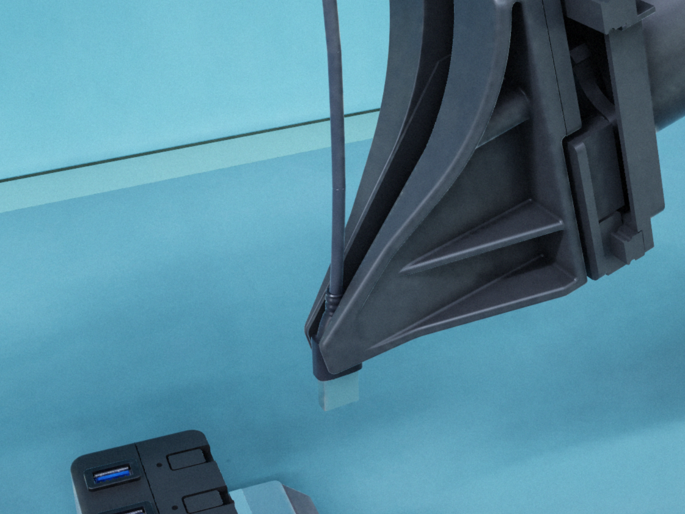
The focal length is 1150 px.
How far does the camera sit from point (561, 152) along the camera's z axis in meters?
0.31

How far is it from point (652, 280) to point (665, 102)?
25.1 cm

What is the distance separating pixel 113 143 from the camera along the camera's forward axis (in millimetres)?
657

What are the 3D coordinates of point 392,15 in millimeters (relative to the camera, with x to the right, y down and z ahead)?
(14, -69, 330)

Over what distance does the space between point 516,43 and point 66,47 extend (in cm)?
38.7

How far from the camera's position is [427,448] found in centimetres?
46.5

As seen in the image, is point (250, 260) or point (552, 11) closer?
point (552, 11)

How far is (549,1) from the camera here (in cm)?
28.7

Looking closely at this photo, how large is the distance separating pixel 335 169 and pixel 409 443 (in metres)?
0.19

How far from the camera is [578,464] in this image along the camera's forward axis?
457mm

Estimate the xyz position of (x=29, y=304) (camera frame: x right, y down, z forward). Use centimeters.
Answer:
(-15.0, 2.3, 54.8)

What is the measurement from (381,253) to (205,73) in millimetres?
366

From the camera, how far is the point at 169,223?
607mm

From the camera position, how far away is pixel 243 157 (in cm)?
66.5

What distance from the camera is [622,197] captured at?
12.95 inches

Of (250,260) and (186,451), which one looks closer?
(186,451)

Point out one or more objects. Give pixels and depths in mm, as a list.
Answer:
- black usb cable [333,95]: 295 mm

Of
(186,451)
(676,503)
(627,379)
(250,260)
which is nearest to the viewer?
(186,451)
